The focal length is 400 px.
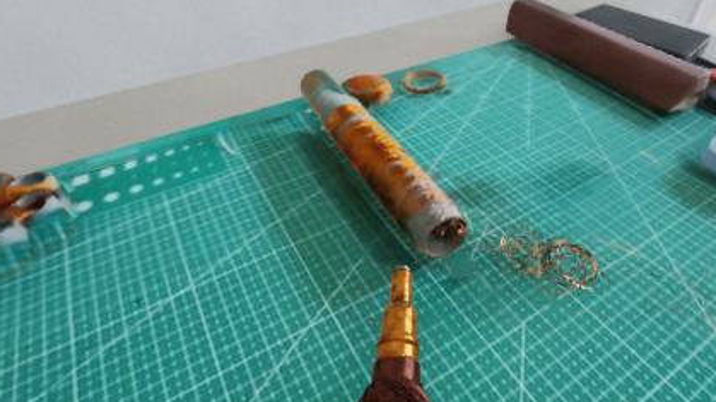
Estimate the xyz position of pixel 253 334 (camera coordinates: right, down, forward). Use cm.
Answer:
(-4.2, 5.9, 18.4)

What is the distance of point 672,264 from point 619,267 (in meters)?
0.028

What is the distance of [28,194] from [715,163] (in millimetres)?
393

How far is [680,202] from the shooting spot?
0.209 metres

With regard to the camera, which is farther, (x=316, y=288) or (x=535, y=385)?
(x=316, y=288)

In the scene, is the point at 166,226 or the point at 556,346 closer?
the point at 556,346

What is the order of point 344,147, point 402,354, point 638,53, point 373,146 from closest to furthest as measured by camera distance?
1. point 402,354
2. point 373,146
3. point 344,147
4. point 638,53

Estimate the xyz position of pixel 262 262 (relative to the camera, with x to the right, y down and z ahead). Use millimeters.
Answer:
(-45, 32, 214)

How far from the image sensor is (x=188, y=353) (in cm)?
18.2

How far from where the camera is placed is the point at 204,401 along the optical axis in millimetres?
165

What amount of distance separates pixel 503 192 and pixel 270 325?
147 millimetres

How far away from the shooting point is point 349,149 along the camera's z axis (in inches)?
9.61

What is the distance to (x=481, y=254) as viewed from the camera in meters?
0.200

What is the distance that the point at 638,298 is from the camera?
169 millimetres

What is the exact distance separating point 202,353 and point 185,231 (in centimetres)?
7.9

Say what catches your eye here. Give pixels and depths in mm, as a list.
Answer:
- long reddish-brown bar (576, 47): 329 mm
- copper-wound tube (416, 209): 191 mm

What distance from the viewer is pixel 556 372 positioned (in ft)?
0.495

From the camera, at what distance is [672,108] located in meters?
0.262
